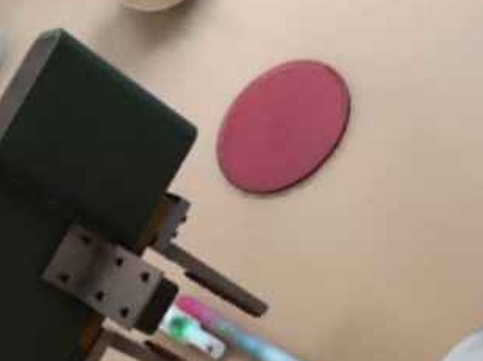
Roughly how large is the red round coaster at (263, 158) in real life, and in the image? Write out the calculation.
Real size ~ 9.3 cm
Edges: (229, 181), (338, 72)
Apparent size = sqrt((338 - 229)**2 + (181 - 72)**2) = 154 px
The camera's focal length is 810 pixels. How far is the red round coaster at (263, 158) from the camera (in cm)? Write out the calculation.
Distance = focal length * real size / apparent size = 810 * 9.3 / 154 = 48.9 cm
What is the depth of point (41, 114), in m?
0.320
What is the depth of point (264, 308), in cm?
38.9
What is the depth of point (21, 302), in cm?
33.3
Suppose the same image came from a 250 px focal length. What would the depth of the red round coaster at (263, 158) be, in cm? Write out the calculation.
Distance = focal length * real size / apparent size = 250 * 9.3 / 154 = 15.1 cm
